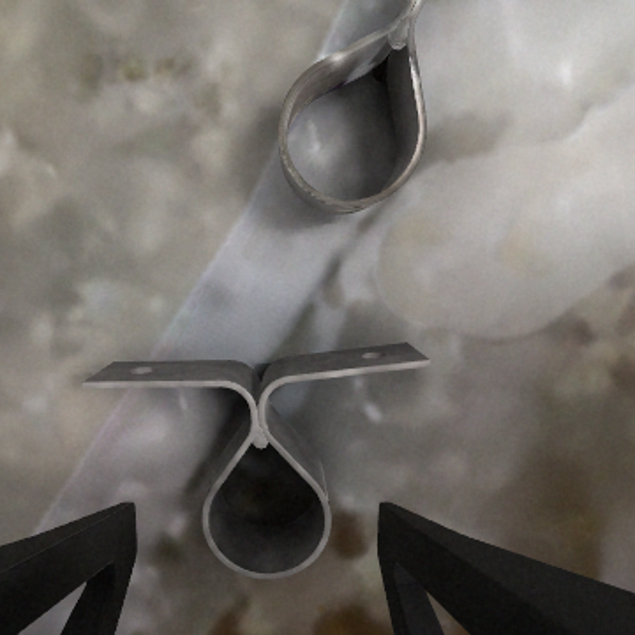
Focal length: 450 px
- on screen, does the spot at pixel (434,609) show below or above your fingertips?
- below
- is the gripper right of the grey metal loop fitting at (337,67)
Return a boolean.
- false
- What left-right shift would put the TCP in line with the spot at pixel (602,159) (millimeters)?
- right 103 millimeters
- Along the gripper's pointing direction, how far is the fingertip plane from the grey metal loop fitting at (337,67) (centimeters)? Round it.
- 2 centimeters
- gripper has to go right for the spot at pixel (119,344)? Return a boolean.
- false
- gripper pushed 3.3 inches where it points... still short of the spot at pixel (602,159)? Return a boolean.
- false
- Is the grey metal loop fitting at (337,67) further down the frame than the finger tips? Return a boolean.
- false
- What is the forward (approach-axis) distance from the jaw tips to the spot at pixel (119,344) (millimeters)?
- 42 millimeters
